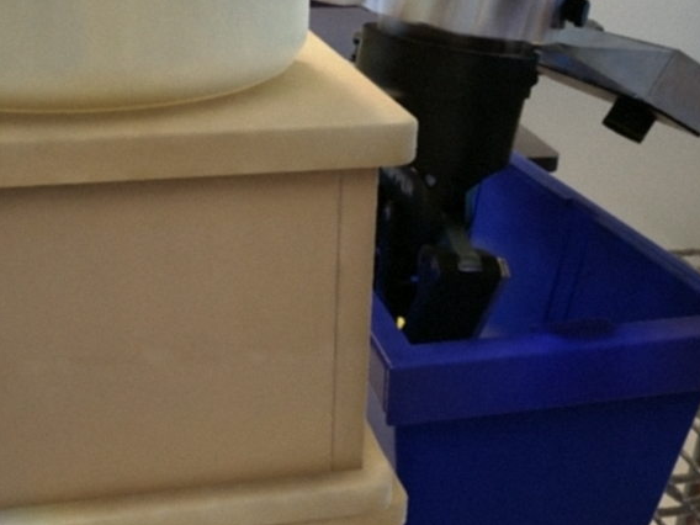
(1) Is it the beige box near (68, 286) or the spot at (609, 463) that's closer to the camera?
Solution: the beige box near (68, 286)
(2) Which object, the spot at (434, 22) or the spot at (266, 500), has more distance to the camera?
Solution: the spot at (434, 22)
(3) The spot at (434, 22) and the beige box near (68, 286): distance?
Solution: approximately 19.0 centimetres
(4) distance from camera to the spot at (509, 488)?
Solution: approximately 32.0 centimetres
